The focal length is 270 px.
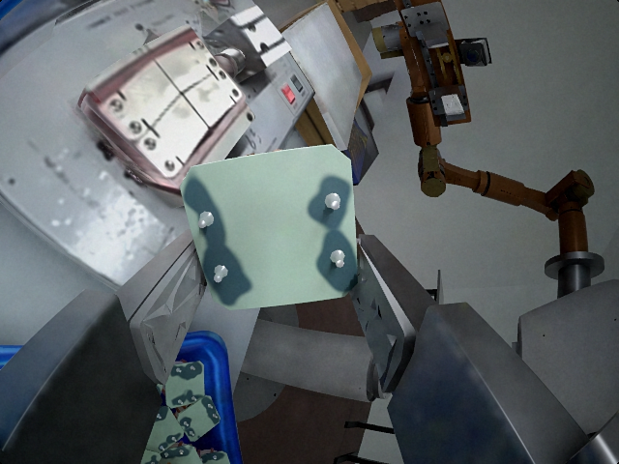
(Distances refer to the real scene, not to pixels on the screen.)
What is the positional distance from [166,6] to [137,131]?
12.1cm

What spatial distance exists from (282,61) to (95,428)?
0.956ft

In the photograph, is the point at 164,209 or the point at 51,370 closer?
the point at 51,370

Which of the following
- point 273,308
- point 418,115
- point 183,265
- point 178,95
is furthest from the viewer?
point 273,308

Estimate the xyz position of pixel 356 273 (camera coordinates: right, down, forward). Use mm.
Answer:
(11, 10, 61)

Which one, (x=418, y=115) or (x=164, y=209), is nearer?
(x=164, y=209)

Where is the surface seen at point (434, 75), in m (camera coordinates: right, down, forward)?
(0.124, -0.155, 0.211)

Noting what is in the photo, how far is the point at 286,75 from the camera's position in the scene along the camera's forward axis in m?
0.236

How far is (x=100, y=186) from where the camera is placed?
100mm

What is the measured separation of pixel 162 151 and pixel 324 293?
0.100 m

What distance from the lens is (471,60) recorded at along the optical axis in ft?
0.578

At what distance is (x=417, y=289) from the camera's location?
4.6 cm

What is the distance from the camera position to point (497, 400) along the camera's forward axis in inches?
0.67

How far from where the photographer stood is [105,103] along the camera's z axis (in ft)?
0.264

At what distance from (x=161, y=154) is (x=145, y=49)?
0.058m

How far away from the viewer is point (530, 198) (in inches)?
20.42

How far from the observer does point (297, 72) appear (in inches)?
9.94
